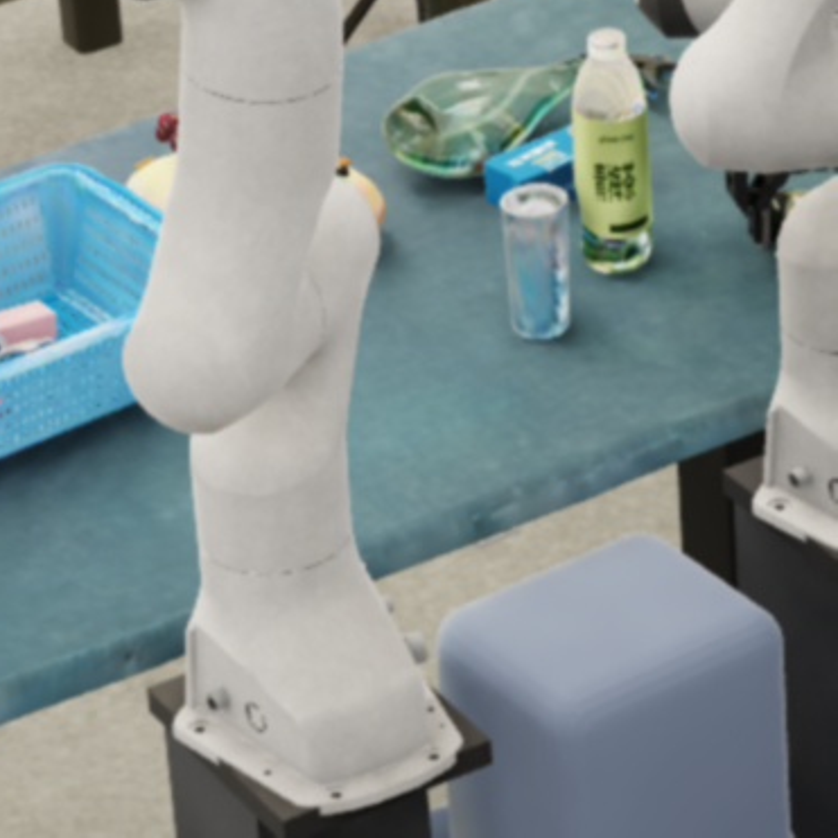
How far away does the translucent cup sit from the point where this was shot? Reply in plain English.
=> Its depth is about 4.39 m.
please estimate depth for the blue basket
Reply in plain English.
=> The blue basket sits about 4.54 m away.
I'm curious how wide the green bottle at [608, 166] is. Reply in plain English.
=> It's about 0.06 m across.
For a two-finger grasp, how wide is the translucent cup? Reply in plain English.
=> roughly 0.05 m
